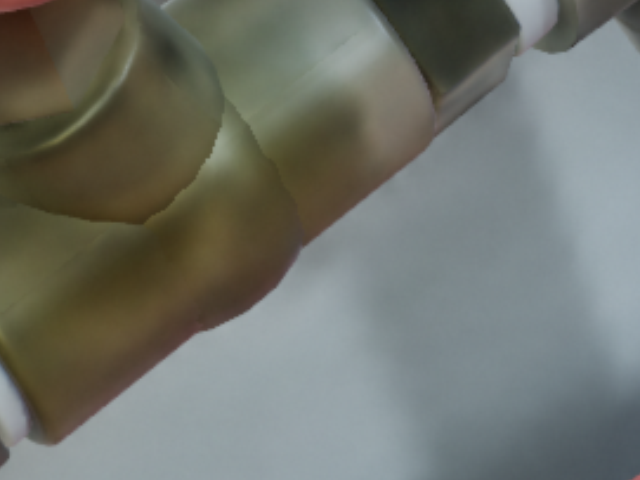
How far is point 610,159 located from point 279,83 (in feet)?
0.36

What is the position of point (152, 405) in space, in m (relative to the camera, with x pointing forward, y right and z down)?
(0.465, -0.020, 0.020)

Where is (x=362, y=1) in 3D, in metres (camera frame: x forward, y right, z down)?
(0.377, 0.004, -0.023)

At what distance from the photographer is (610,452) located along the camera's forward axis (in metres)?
0.51

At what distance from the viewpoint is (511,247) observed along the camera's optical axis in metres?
0.48

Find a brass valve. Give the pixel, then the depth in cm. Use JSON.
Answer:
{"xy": [277, 91], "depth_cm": 37.4}

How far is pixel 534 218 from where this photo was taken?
1.568 feet

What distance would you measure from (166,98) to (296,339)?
0.11 metres

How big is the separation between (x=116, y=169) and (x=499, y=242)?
121 mm

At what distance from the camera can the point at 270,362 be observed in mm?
471

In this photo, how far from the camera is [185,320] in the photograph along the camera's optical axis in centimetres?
37.6

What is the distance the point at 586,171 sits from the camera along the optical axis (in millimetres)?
477

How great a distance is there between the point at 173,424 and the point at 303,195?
97 mm

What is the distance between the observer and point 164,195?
0.37 m

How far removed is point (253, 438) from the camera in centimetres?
47.8
